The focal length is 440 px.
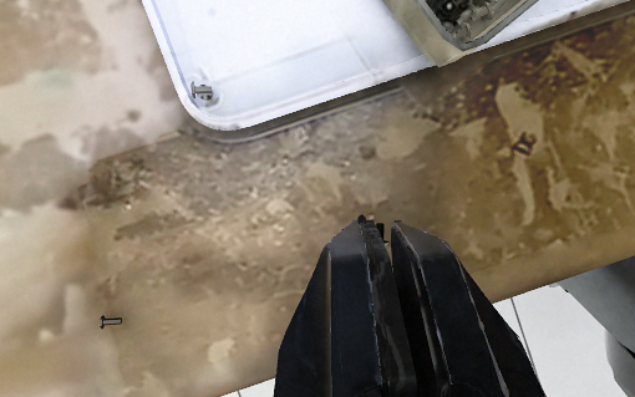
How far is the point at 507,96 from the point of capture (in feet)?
0.43

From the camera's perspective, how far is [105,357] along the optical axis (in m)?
0.14

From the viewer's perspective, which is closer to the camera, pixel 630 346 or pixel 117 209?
pixel 117 209

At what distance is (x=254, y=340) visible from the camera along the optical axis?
14.2 cm

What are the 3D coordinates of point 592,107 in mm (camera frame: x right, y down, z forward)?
(85, -28, 130)

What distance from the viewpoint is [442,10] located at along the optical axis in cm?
10.9

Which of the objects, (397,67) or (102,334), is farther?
(102,334)

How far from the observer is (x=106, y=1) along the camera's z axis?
0.14 metres

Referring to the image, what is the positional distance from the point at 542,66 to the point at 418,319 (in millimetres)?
102

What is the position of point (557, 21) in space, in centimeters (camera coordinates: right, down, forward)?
(6.9, -5.1, 12.1)

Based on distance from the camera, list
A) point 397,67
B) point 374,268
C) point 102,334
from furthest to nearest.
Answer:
point 102,334 → point 397,67 → point 374,268

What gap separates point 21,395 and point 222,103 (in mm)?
112

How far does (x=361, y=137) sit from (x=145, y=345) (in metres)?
0.09

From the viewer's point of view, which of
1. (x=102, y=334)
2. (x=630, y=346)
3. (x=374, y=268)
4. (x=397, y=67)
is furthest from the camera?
(x=630, y=346)

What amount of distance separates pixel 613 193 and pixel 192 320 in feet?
0.45

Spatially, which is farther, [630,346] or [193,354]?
[630,346]

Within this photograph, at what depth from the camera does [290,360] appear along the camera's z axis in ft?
0.21

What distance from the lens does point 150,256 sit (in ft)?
0.46

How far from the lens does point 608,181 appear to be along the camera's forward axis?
0.13 m

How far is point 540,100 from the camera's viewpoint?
13.1 cm

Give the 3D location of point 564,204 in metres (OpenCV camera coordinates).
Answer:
(0.078, 0.002, 0.133)

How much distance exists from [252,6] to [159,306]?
95 mm
